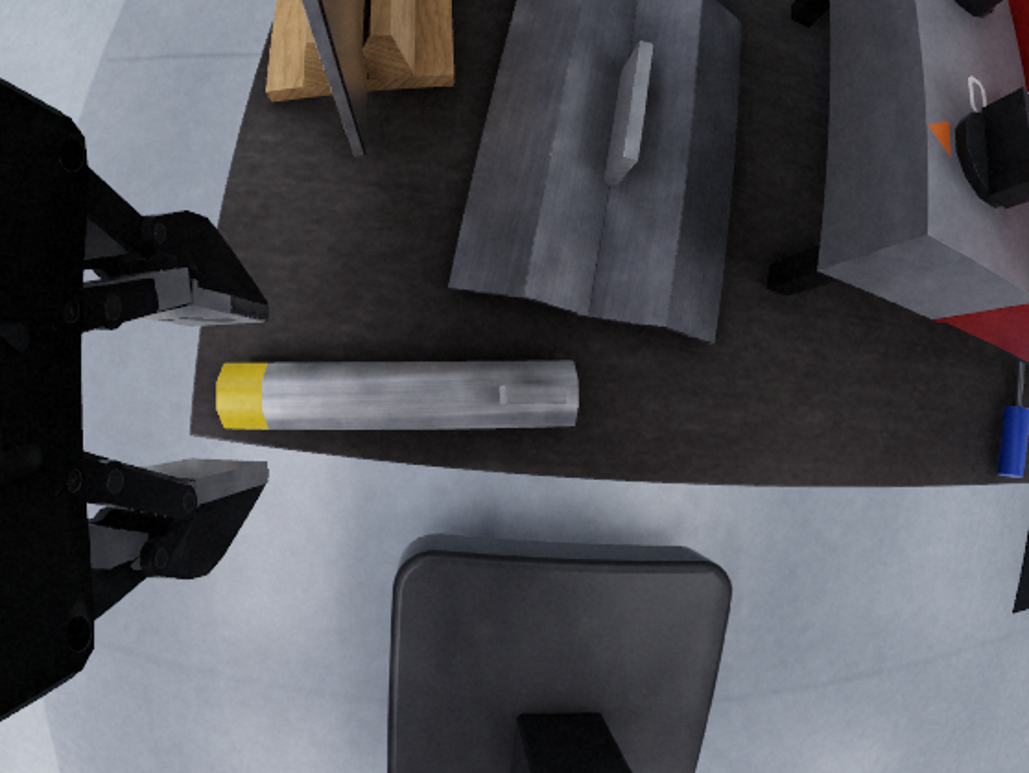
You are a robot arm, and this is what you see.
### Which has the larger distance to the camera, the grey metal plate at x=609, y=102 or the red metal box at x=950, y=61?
the grey metal plate

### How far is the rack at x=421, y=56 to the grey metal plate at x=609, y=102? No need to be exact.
approximately 8 centimetres

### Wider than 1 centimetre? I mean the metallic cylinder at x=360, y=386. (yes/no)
yes

